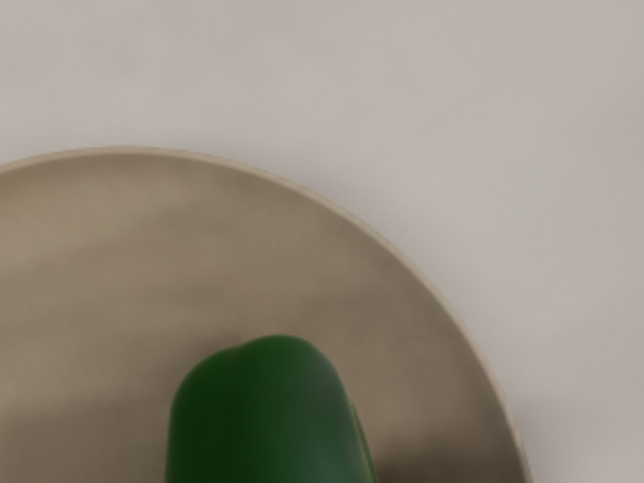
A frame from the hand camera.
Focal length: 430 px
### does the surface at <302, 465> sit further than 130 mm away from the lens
No

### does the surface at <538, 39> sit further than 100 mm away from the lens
Yes

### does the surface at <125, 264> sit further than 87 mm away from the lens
Yes

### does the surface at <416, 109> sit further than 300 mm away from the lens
No

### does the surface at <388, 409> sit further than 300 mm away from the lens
No

